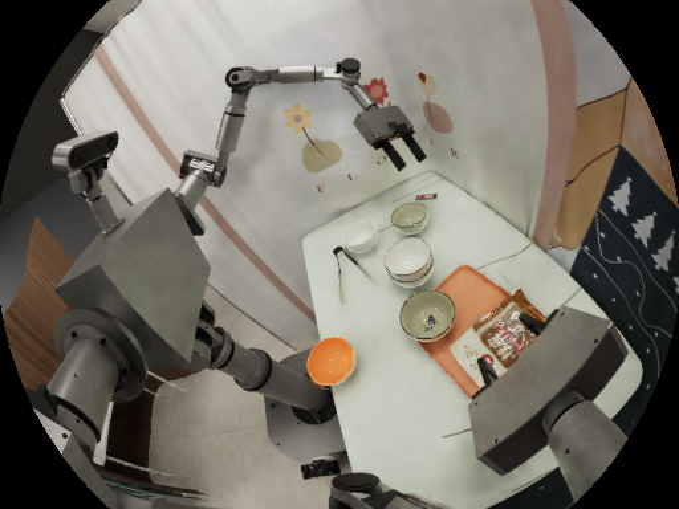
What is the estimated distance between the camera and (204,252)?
2.960 ft

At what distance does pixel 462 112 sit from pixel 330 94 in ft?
1.263

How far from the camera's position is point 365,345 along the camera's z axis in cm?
51.5

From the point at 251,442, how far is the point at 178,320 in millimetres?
1341

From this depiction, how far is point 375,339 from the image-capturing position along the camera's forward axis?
51.2cm

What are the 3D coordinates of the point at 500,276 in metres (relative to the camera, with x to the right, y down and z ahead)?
(0.374, 0.051, 0.459)

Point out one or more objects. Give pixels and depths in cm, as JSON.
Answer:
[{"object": "brown-rimmed white bowl", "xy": [414, 260], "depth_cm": 57.3}, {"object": "orange bowl", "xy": [330, 361], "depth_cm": 51.7}, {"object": "beige grey bowl", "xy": [403, 218], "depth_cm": 72.5}]

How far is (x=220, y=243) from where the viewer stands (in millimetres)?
906

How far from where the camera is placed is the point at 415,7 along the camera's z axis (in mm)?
304

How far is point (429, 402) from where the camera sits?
36.2 cm

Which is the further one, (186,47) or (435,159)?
(435,159)

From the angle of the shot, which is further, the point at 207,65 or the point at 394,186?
the point at 394,186

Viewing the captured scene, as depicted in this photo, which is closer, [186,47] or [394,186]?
[186,47]

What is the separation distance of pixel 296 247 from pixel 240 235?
24.2 cm

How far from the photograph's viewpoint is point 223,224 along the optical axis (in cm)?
86.6

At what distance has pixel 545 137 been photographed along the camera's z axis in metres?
0.263

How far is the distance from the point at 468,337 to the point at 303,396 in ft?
2.020

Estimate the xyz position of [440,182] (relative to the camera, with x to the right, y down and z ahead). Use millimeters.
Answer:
(380, -271, 801)
